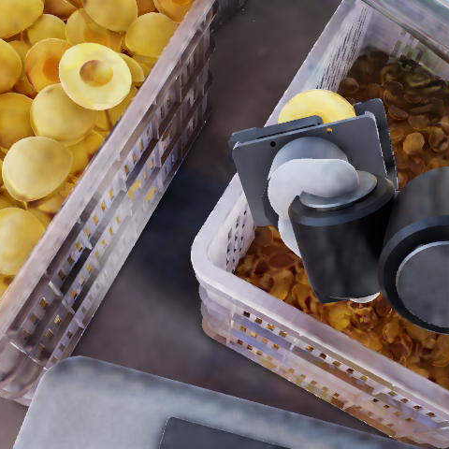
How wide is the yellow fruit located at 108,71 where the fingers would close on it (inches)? 2.8
